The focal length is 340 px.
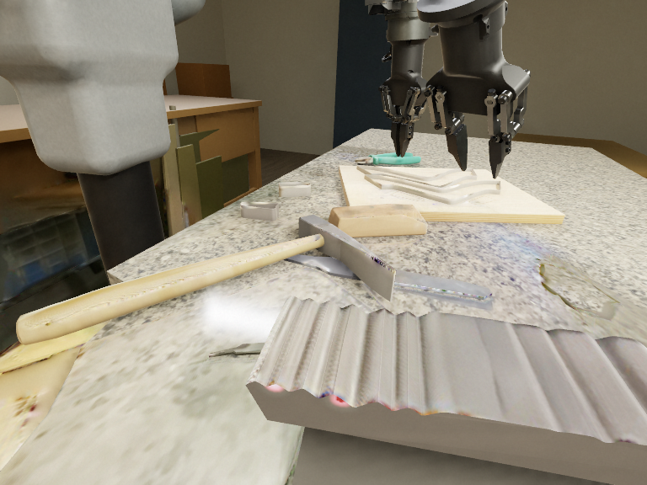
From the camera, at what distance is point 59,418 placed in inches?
8.34

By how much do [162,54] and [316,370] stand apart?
696 mm

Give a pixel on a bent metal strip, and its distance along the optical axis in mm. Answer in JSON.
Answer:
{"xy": [369, 167], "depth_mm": 719}

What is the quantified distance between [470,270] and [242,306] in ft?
0.843

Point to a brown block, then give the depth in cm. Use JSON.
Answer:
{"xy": [377, 215], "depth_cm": 45.0}

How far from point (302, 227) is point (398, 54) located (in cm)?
32.2

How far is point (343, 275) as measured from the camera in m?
0.367

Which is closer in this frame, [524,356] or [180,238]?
[524,356]

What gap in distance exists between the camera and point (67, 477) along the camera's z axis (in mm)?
182

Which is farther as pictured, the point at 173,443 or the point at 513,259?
the point at 513,259

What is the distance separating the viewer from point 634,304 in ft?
1.127

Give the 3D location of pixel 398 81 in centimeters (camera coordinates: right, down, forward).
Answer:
(12.2, -26.4, 56.0)

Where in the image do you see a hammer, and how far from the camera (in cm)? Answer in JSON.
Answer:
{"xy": [77, 311], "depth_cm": 26.9}

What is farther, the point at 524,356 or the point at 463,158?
the point at 463,158

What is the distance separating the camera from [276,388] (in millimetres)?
152

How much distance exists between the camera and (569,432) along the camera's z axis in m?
0.134

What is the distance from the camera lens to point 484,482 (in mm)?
173

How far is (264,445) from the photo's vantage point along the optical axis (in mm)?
201

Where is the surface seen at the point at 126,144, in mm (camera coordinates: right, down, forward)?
(-347, -173, 602)

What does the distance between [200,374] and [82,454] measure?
7.6cm

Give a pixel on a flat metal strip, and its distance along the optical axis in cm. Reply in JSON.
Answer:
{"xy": [474, 292], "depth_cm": 34.5}
